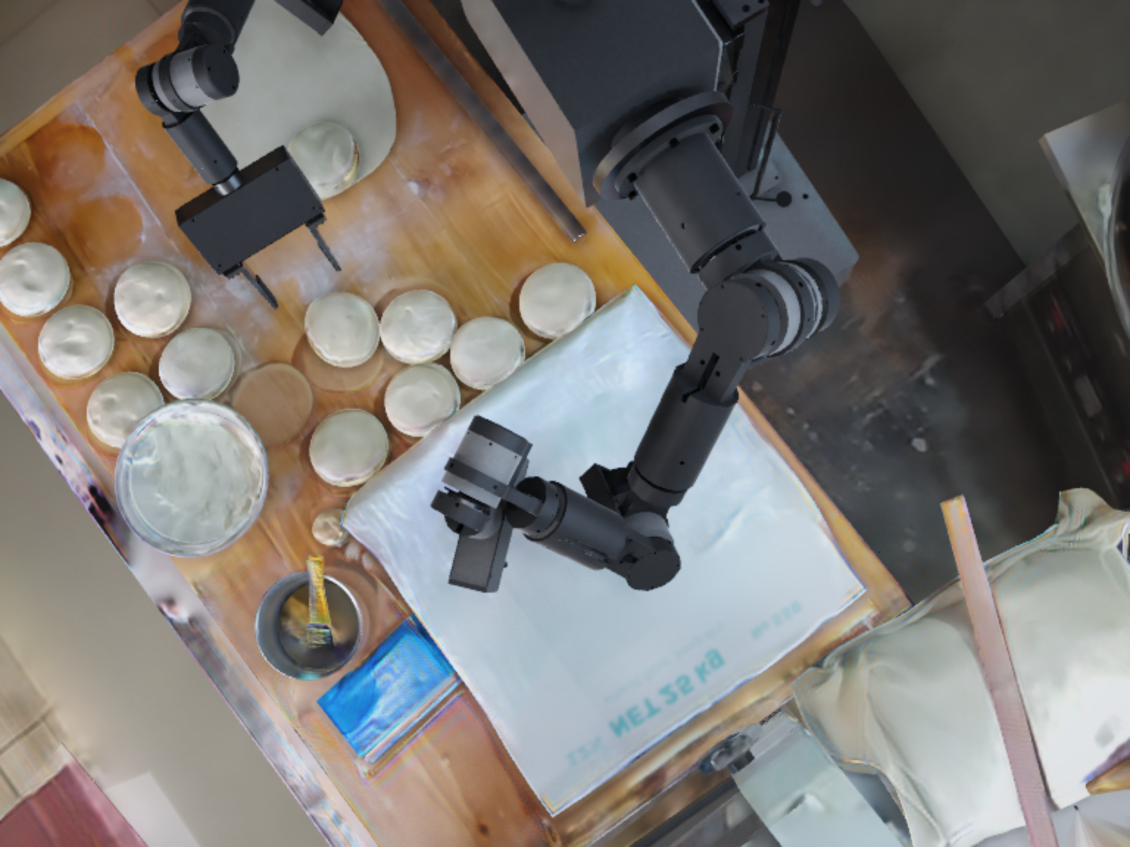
1. Could you tell me whether the flat blue rectangle would fit into a gap 0.06 m wide?
No.
2. The steel flour bowl at (177,493) — how wide is it in reality?
About 0.2 m.
3. Estimate the distance between the camera and the flat blue rectangle.
About 1.6 m.
